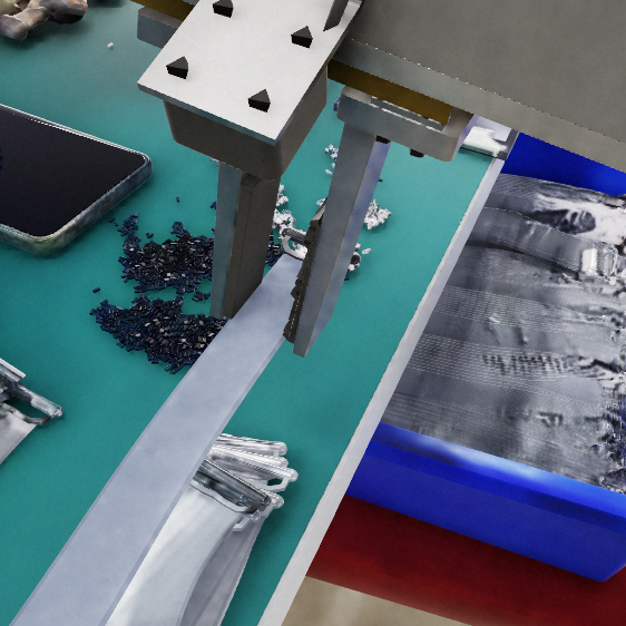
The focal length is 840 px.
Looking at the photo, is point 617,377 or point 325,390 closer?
point 325,390

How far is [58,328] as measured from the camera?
35.0 centimetres

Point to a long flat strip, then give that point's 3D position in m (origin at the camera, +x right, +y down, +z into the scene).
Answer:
(124, 518), at (-0.042, 0.046, 0.194)

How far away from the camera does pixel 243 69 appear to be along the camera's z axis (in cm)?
14.6

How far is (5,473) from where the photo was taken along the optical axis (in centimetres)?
29.9

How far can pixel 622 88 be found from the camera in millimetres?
143

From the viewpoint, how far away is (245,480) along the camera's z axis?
0.947ft

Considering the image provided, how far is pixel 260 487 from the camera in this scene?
0.287m

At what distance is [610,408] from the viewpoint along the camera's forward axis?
59.7cm

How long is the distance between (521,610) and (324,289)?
16.30 inches

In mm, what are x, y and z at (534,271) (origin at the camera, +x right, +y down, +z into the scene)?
(185, -35, 691)

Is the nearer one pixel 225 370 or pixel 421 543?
pixel 225 370

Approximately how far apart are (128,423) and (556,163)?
576 millimetres

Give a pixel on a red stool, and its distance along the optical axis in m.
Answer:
(460,571), 0.569 m

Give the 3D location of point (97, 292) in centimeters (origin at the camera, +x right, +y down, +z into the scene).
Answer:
(-9.3, -0.9, 36.6)

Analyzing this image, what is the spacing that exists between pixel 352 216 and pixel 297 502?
0.128 m

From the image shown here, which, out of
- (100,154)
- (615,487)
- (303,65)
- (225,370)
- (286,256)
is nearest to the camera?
(303,65)

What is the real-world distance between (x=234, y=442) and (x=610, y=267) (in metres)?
0.475

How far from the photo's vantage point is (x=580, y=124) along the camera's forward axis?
150mm
